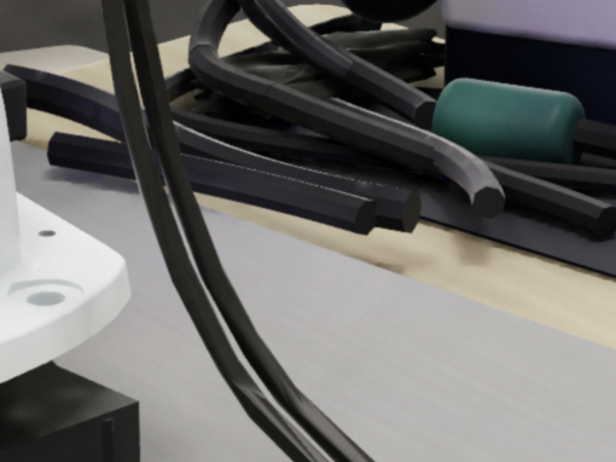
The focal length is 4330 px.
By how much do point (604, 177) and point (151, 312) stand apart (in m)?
0.159

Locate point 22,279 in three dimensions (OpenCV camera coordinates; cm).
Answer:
(-6.3, 1.1, 95.7)

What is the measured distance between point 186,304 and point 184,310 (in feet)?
0.543

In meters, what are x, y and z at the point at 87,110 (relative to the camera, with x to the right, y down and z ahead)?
(-0.061, -0.033, 1.208)

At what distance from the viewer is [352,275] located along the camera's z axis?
111.5cm

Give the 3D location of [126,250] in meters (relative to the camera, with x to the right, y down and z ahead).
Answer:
(-0.047, 0.005, 1.131)

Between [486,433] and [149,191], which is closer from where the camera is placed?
[149,191]

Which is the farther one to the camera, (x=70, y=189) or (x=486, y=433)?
(x=70, y=189)

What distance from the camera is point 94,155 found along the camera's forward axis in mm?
1173

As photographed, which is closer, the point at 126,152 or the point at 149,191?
the point at 149,191

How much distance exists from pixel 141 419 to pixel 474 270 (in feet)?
0.488

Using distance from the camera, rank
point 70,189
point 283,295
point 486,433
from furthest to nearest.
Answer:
point 70,189
point 283,295
point 486,433

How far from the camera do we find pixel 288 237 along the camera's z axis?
1140 mm

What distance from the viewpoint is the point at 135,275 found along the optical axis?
3.658ft

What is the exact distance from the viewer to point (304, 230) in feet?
3.854

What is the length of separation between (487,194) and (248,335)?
22.3 cm

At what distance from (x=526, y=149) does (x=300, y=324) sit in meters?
0.142

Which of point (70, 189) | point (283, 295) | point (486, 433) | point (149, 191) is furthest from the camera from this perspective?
point (70, 189)

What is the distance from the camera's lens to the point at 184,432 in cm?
102.1

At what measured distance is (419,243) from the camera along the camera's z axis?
116.5cm

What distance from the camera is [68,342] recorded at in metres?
0.943

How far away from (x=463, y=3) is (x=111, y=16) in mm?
328

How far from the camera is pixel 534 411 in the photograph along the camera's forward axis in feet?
3.386
